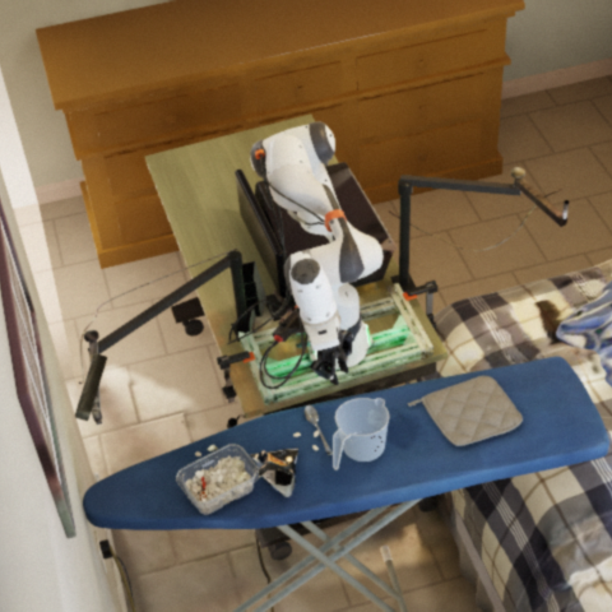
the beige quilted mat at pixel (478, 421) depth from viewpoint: 3.1 m.
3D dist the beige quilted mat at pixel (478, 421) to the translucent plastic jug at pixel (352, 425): 0.3 m.
